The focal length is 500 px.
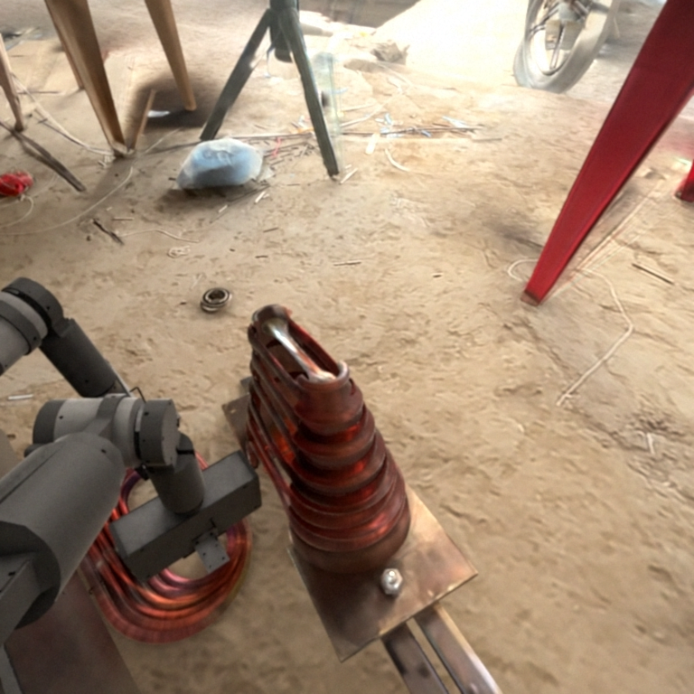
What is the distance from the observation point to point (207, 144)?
1.261 metres

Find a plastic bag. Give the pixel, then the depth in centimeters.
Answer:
(201, 173), 123.1 centimeters

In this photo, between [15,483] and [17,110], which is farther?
[17,110]

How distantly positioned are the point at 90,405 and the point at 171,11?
1.405 meters

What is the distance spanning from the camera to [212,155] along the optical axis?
48.46 inches

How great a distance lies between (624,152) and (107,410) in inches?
28.13

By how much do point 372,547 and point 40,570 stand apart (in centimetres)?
35.8

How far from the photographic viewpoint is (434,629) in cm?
50.0

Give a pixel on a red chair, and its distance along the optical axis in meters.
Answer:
(651, 102), 0.630 meters

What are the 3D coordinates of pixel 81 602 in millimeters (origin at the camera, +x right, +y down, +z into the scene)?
(-292, 281, 545)

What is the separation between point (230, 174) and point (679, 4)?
944 millimetres

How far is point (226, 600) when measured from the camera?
62.2 centimetres

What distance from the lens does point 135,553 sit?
0.500 metres

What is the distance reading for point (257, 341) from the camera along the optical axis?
0.563 m

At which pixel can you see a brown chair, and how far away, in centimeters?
[83, 48], 119.6 centimeters

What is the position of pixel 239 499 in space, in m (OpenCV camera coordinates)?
(-0.123, 0.175, 0.571)

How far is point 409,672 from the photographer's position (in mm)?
472

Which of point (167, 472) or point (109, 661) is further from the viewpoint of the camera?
point (109, 661)

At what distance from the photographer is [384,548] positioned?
0.543 meters

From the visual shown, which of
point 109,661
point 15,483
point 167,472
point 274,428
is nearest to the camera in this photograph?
point 15,483
